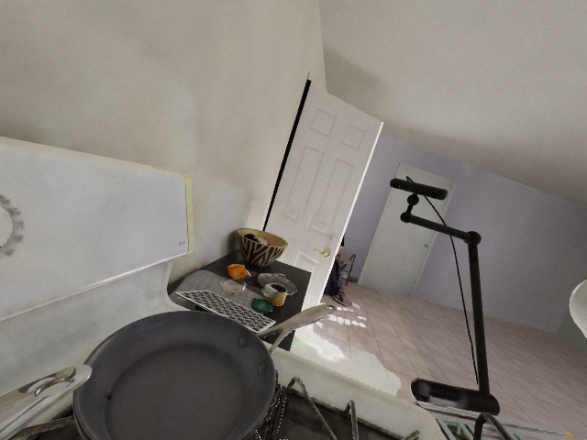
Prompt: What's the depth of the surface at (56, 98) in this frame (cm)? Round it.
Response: 40 centimetres

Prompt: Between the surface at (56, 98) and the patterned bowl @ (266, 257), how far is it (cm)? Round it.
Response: 97 centimetres

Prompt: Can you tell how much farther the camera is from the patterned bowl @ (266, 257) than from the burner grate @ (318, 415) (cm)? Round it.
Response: 93 centimetres

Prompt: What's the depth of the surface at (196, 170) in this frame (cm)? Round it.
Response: 83 centimetres

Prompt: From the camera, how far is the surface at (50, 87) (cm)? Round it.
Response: 38 centimetres

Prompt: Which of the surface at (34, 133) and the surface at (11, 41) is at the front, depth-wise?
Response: The surface at (11, 41)

